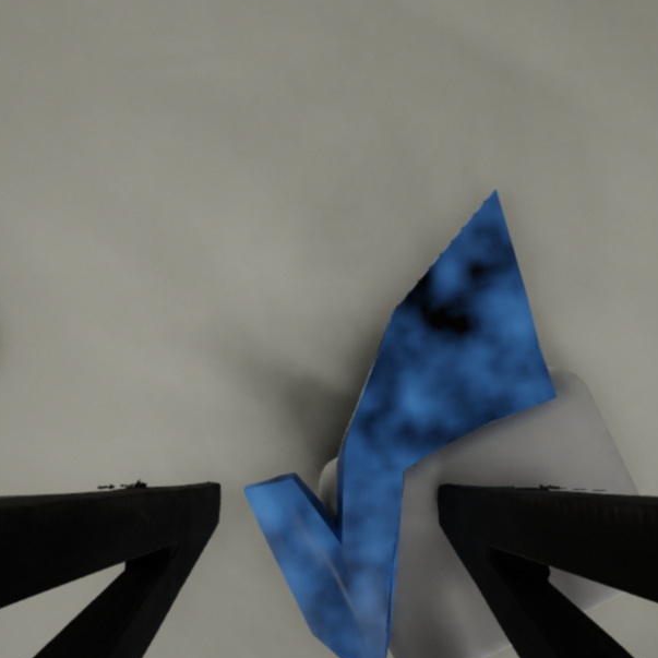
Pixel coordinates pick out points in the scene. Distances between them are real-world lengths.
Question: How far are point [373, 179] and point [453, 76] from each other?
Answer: about 5.0 cm

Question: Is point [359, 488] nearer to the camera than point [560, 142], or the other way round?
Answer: point [359, 488]

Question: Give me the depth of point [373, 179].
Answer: about 14.1 cm

